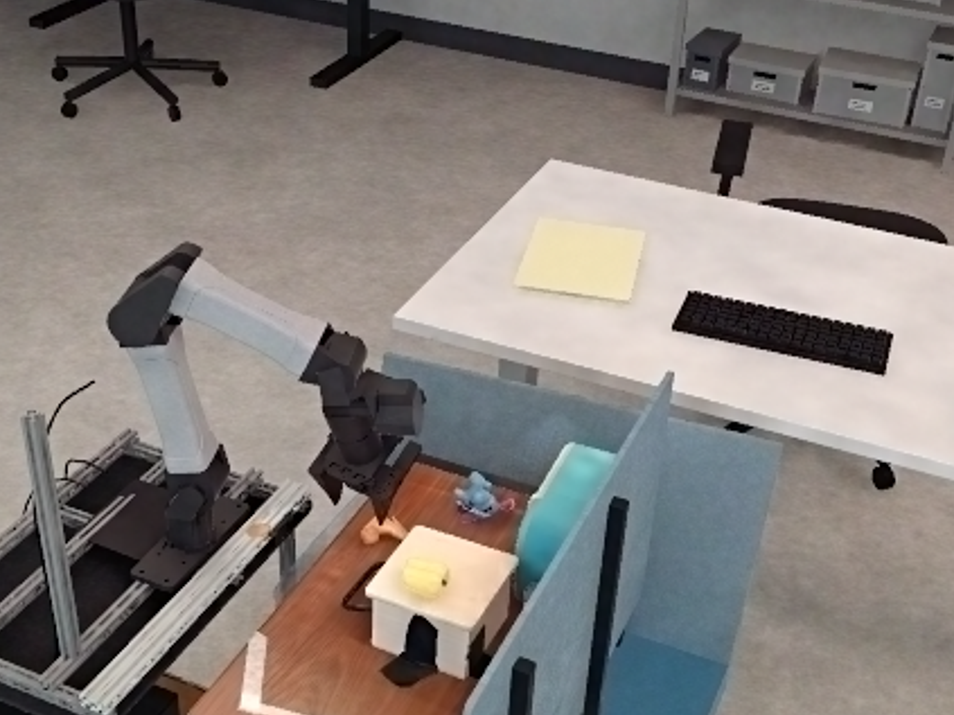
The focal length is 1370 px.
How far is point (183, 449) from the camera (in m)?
1.785
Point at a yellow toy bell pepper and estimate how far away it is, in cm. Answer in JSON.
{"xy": [434, 587], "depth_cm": 167.3}
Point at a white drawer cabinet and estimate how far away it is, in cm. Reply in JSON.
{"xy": [420, 652], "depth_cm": 173.6}
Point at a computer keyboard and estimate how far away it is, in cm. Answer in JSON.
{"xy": [804, 334], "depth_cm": 232.9}
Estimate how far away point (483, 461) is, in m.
2.095
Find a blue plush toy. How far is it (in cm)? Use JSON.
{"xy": [479, 497], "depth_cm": 196.6}
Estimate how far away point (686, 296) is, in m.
2.426
